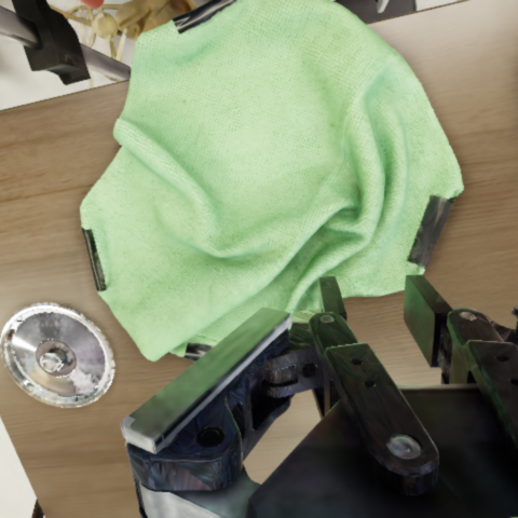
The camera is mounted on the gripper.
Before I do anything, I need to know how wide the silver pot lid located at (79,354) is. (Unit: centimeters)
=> 9.8 cm, roughly.
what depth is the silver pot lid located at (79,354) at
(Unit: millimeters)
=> 321 mm or so.
